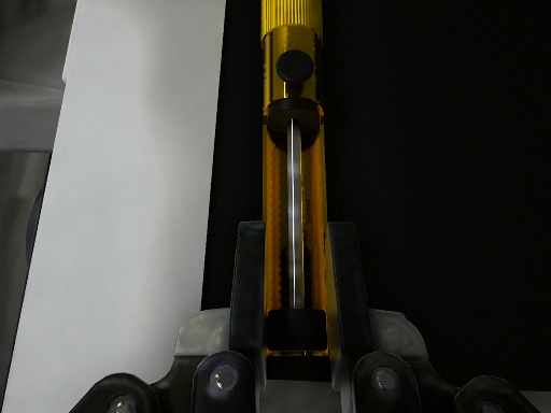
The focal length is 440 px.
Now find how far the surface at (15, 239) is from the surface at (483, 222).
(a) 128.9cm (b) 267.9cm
(a) 128.9cm
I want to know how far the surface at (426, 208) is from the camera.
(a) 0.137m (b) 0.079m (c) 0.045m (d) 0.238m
(a) 0.137m
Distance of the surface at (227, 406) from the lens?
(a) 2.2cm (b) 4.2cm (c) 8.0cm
(c) 8.0cm
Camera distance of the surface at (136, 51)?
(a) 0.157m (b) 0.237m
(a) 0.157m
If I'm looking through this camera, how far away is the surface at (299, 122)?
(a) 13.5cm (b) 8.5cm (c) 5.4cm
(a) 13.5cm
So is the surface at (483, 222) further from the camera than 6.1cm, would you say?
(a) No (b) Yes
(b) Yes
